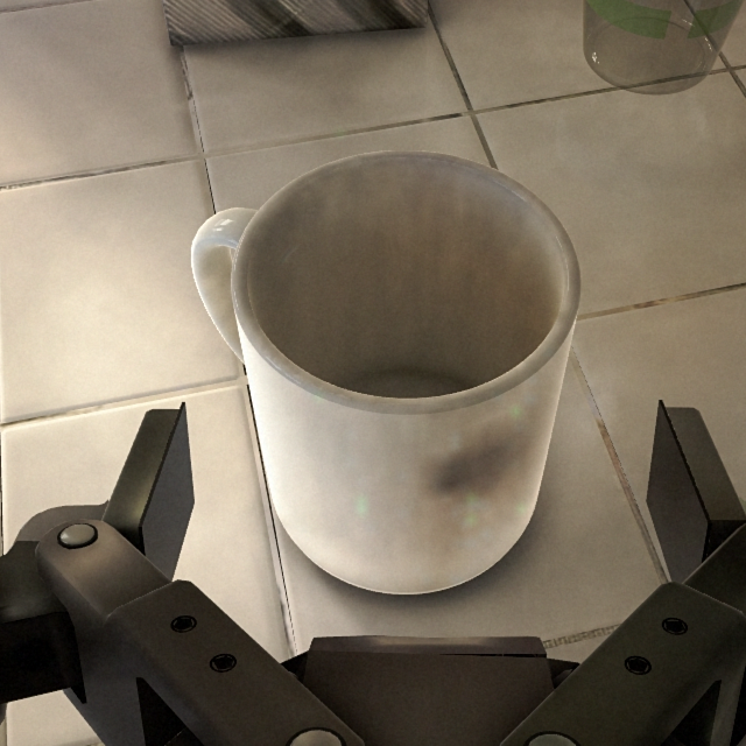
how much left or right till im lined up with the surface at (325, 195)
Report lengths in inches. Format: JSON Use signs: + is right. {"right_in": -0.9}
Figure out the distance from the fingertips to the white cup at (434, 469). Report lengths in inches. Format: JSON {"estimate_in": 2.1}
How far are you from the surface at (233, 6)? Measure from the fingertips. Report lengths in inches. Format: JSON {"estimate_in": 12.0}
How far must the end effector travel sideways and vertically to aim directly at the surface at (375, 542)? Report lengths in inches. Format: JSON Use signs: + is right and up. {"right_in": -0.4, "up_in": -2.8}
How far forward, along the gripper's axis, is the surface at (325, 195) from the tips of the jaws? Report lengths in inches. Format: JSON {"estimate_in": 3.8}
